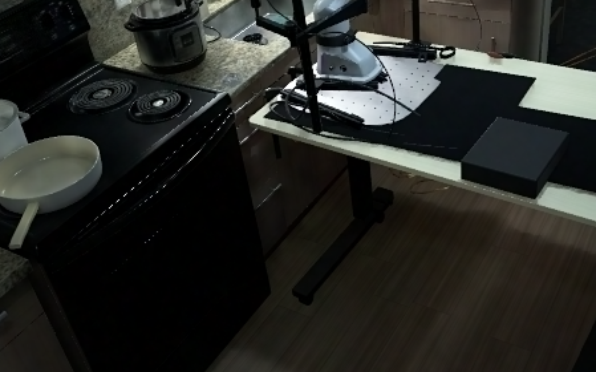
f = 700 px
the drawer at pixel (433, 0) vs the pale pan at pixel (55, 180) nearer: The pale pan.
direct distance the oven door at pixel (113, 273)–the spot at (357, 77): 0.95 m.
distance from camera to the spot at (357, 77): 2.22 m.
the oven door at pixel (113, 273) z distance from camera: 1.89 m.
depth reading for the spot at (199, 164): 2.09 m.
the spot at (74, 116) camera distance: 2.14 m.
farthest of the spot at (268, 218) and the spot at (207, 273): The spot at (268, 218).
